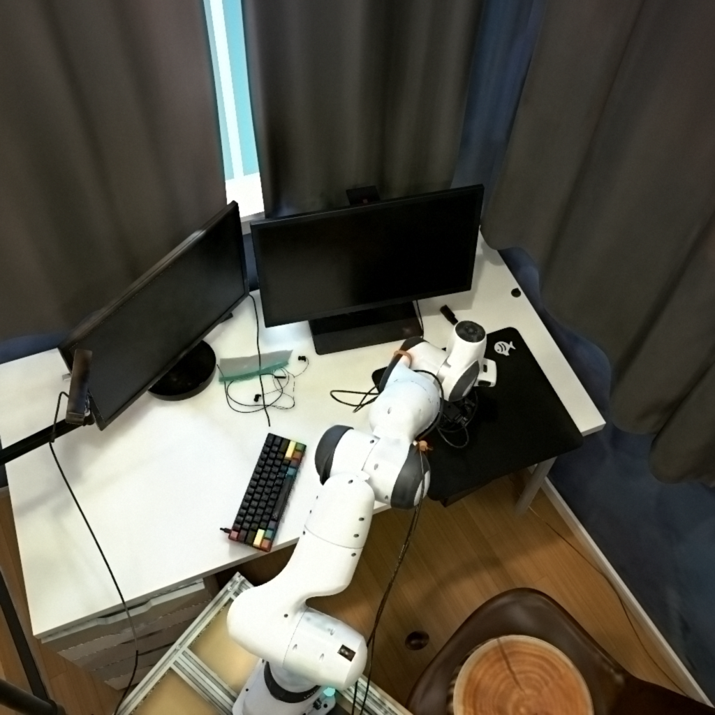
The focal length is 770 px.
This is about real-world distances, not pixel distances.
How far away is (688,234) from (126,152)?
1.188 metres

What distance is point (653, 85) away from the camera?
4.750 feet

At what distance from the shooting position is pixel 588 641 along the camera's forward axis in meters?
1.970

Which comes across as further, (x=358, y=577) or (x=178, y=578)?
(x=358, y=577)

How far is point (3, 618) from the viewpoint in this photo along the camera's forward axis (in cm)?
243.1

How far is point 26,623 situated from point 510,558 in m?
1.573

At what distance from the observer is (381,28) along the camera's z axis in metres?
1.623

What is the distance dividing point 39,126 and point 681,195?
1289 mm

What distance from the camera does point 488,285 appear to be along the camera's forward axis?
2.278 m

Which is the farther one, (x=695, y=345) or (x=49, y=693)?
(x=49, y=693)

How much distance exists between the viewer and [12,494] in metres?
1.879

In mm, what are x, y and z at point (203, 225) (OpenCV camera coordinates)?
(-357, -305, 1786)

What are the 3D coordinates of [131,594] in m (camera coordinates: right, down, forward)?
(-0.516, 0.541, 1.758)

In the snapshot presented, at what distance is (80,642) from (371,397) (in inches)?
36.39

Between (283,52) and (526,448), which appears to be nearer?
(283,52)

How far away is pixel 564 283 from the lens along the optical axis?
76.52 inches

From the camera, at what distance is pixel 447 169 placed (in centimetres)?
194.1
